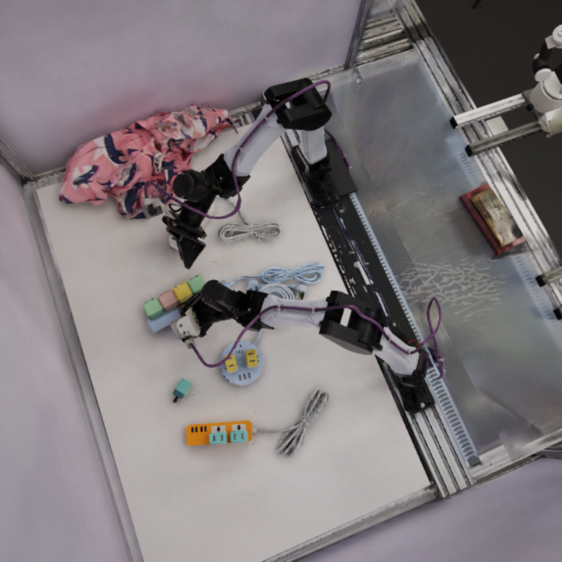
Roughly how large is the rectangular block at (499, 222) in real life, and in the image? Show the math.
Physical size ≈ 16.3 cm
Endpoints: (480, 193), (512, 241)
Size in the image = √((512 − 480)² + (241 − 193)²) = 58 px
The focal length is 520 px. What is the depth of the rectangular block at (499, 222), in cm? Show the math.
Depth = focal length × physical size / size in the image = 520 × 16.3 / 58 = 146.1 cm
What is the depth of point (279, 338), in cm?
136.1
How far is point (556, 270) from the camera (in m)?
1.423
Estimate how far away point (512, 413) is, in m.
1.336
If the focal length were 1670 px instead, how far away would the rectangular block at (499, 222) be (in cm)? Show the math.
Depth = focal length × physical size / size in the image = 1670 × 16.3 / 58 = 469.3 cm
